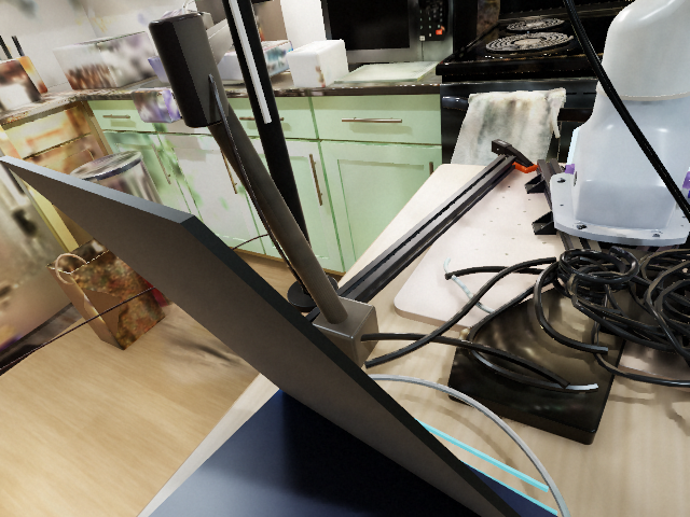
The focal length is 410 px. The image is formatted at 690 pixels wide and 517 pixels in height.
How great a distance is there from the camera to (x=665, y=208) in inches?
18.58

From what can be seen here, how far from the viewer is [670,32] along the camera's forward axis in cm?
43.9

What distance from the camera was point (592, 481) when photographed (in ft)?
1.045

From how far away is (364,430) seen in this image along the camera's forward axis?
25.3 cm

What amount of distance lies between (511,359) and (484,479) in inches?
5.40

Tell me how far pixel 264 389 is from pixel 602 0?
1.457 m

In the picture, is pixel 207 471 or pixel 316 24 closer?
pixel 207 471

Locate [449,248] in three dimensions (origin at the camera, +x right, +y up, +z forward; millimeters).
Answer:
(148, 15, 584)

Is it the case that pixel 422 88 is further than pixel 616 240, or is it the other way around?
pixel 422 88

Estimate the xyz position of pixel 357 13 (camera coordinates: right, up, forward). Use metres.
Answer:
(0.040, 0.786, 1.313)

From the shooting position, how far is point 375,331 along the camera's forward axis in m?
0.462

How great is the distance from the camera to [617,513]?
0.299 meters

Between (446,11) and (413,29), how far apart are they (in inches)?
4.62

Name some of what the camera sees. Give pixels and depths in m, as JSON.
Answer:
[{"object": "stove burner coil", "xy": [530, 44], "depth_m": 0.964}, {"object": "white container", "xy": [303, 65], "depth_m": 1.227}, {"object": "cutting board", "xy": [405, 74], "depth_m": 1.166}]

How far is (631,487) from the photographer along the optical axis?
1.022 feet

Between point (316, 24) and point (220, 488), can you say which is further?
point (316, 24)

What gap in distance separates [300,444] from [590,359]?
279 mm

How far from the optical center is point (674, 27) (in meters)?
0.435
